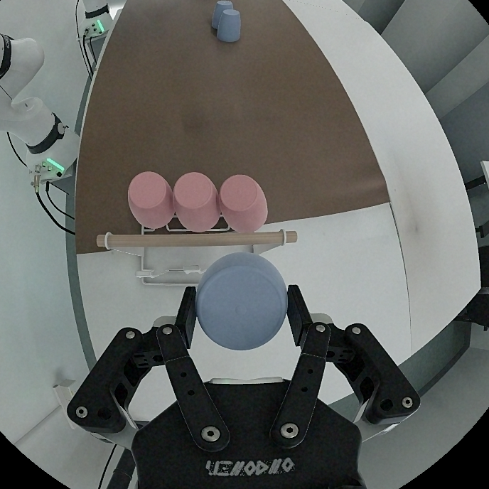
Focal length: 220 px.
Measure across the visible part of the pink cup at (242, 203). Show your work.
Actual size ~ 6.6 cm
Opposite edges: (221, 211), (264, 196)
Size in the image = sqrt((264 - 221)**2 + (211 - 196)**2) = 46 px
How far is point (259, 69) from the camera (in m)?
0.55
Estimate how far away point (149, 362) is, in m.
0.09
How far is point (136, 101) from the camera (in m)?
0.48
